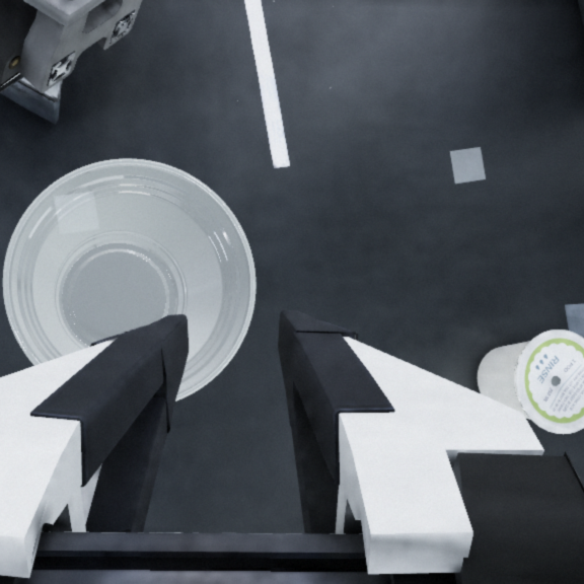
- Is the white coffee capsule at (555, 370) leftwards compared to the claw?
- no
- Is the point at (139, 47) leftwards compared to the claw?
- yes
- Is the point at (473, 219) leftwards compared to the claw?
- no
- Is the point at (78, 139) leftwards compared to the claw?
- yes
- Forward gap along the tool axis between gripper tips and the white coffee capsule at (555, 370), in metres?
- 0.139 metres
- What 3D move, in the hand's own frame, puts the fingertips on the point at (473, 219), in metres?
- 0.134 metres right; 0.057 metres down; 0.216 metres forward
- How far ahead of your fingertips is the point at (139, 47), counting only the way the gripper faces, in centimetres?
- 22.5 centimetres
